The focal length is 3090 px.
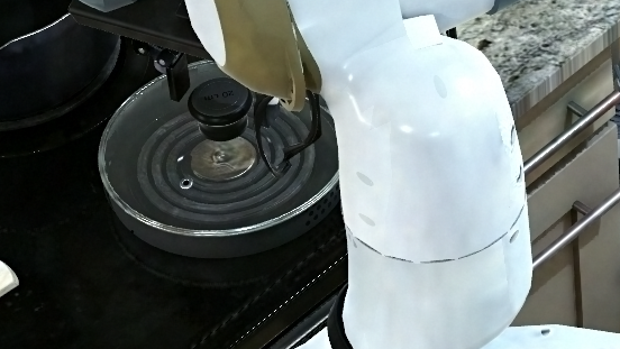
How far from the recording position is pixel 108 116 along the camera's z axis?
8.414 feet

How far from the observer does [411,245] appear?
1796 mm

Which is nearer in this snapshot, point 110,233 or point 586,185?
point 110,233

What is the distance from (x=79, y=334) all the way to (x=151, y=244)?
0.106m

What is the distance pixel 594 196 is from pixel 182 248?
1.757ft

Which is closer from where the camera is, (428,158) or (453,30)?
(428,158)

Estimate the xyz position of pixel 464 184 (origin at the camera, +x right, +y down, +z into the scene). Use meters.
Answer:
(0.089, 0.006, 1.772)

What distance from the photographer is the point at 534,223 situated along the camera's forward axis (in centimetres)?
277.5

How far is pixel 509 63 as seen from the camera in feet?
8.680

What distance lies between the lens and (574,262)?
113.01 inches

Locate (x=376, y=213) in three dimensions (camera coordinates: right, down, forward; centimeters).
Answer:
(3.9, 2.3, 179.4)

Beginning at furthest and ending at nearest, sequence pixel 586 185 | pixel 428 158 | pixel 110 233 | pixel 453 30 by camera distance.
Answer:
pixel 586 185, pixel 110 233, pixel 453 30, pixel 428 158

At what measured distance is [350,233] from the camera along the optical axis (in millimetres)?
1833

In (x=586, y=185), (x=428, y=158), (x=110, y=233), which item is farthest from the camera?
(x=586, y=185)

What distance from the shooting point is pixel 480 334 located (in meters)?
1.851

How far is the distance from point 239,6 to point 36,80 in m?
0.783

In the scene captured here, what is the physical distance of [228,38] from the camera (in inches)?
69.75

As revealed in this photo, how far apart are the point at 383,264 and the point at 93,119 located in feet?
2.559

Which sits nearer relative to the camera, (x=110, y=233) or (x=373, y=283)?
(x=373, y=283)

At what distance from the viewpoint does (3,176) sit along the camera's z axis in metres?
2.527

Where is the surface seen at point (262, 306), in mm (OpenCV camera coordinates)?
(-37, 102, 2384)

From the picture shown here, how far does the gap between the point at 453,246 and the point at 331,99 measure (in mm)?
111

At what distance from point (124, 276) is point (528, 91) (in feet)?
1.342
